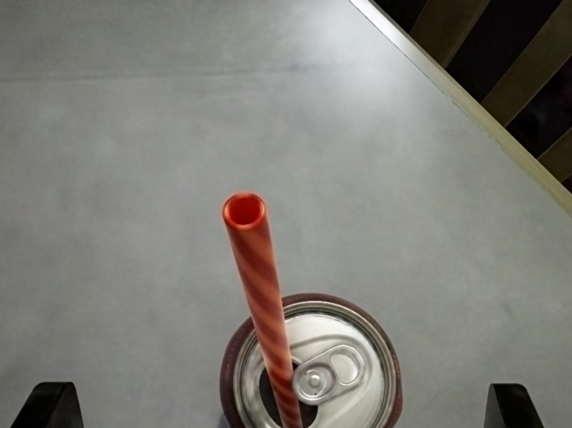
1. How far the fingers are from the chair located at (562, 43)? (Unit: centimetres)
36.1 cm
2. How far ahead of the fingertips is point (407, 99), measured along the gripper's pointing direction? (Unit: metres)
0.260 m
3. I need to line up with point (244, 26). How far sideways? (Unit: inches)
left: 1.4 in
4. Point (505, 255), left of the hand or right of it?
right
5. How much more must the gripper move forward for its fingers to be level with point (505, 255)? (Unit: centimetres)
20.6 cm
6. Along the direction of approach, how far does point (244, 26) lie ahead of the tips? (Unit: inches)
11.0 in
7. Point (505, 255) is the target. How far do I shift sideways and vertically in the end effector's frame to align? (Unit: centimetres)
right: 10.9 cm and down: 7.0 cm
